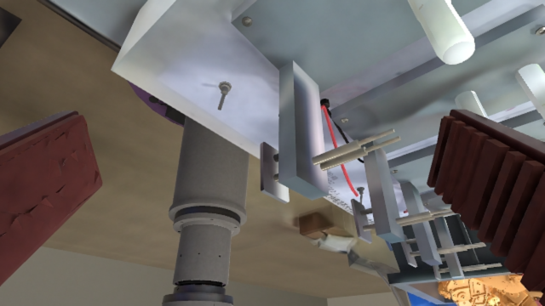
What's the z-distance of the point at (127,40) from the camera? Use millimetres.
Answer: 189 millimetres
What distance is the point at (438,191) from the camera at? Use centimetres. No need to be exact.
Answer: 8 centimetres
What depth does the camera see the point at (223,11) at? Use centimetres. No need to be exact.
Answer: 15 centimetres
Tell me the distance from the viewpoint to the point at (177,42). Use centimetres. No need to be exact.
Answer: 16 centimetres
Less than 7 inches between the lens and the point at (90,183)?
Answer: yes
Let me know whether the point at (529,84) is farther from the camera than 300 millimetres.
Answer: no
